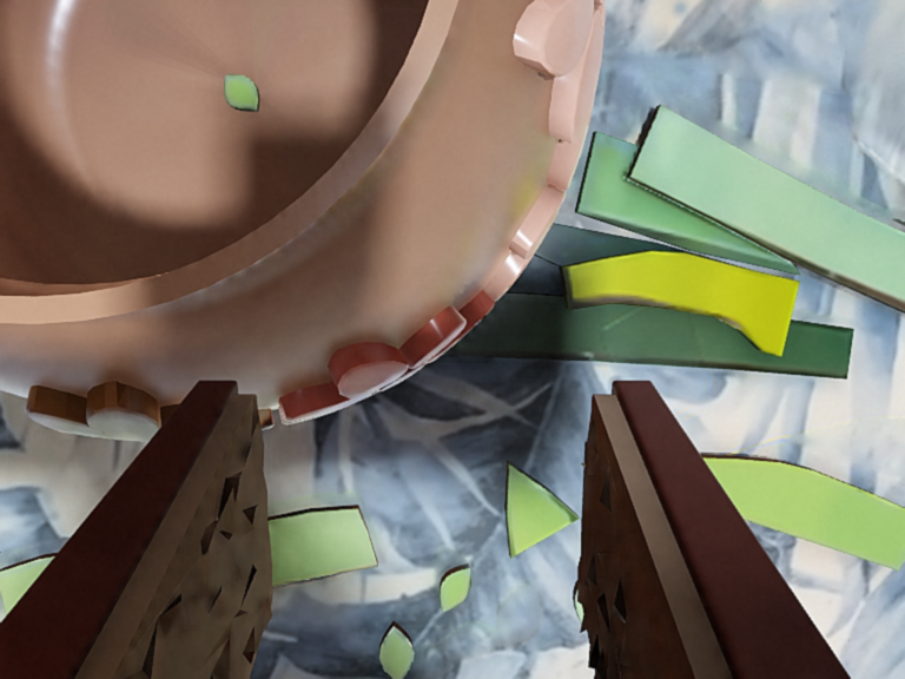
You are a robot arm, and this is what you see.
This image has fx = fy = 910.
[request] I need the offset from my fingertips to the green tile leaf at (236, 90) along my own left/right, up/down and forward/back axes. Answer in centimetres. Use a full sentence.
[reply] The TCP reaches the green tile leaf at (236, 90) after a tool-frame translation of 6.0cm to the left, 1.9cm up and 19.9cm forward.
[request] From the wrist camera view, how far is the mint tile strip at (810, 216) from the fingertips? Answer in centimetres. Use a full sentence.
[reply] Measured from the fingertips, the mint tile strip at (810, 216) is 23.5cm away.
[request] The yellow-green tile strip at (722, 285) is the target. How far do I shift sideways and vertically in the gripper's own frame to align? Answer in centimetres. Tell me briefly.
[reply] You'd move 8.7cm to the right and 4.0cm down.
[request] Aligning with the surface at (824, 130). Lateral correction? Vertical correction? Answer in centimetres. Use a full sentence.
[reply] Lining up the fingers on the surface at (824, 130) means moving them 12.1cm to the right and 0.5cm up.
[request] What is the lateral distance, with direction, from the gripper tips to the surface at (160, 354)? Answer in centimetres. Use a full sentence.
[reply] In the left-right direction, the surface at (160, 354) is displaced from the claw by 3.8cm to the left.
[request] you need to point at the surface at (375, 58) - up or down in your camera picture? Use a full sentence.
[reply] In my own camera frame, to point at the surface at (375, 58) I have to go up.
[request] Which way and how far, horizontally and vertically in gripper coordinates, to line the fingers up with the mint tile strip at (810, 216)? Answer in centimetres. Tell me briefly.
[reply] Shift 11.4cm to the right and 1.9cm down.
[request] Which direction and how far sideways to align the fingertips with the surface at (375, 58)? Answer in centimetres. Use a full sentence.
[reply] Measured sideways from the fingers, the position of the surface at (375, 58) is 2.1cm to the left.
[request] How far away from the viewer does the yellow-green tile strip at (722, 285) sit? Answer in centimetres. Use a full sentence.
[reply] The distance between the lens and the yellow-green tile strip at (722, 285) is 28.6cm.
